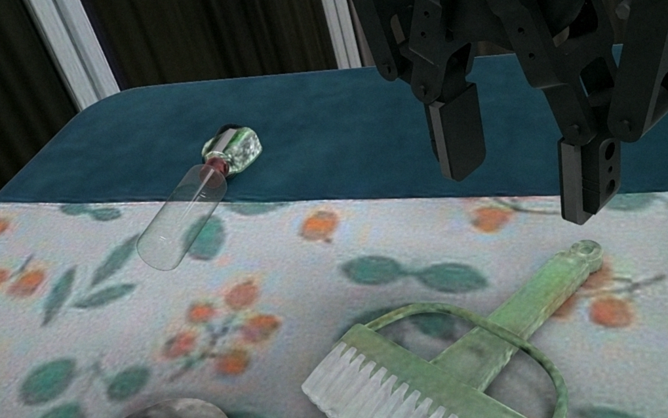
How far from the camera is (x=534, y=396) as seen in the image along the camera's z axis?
31.7 cm

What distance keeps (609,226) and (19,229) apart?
376mm

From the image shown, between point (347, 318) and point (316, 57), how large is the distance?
97.7 centimetres

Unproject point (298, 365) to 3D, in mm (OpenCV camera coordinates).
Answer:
(-17, 73, 362)

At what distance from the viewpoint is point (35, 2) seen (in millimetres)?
837

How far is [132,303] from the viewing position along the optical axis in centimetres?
42.8

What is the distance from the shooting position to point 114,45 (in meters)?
0.921

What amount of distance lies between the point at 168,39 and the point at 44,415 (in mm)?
706

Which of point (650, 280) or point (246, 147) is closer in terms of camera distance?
point (650, 280)

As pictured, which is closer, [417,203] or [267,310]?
[267,310]

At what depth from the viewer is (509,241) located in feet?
1.306

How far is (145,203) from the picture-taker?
51.2 centimetres

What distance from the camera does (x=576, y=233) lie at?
0.391 metres

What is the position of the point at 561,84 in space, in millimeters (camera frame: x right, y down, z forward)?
(74, -40, 251)

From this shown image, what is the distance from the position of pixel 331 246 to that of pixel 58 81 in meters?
0.584

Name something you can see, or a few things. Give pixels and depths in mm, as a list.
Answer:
- green brush (431, 391): 313 mm

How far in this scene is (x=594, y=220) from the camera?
15.60 inches

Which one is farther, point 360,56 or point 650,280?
point 360,56
